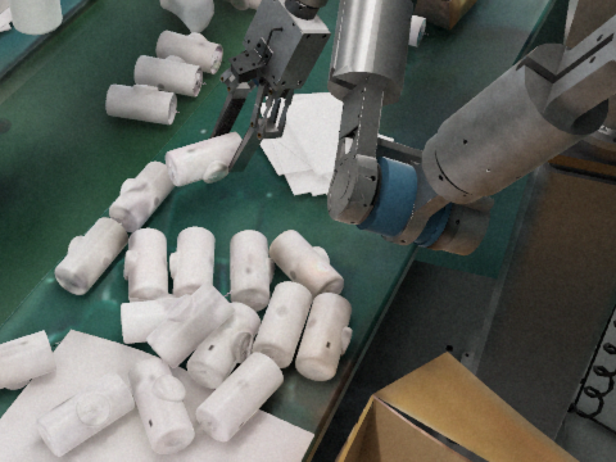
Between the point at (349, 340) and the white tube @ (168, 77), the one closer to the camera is the point at (349, 340).
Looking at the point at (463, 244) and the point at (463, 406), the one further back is the point at (463, 406).
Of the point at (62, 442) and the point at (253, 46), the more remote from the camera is the point at (253, 46).
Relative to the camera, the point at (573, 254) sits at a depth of 1.178 m.
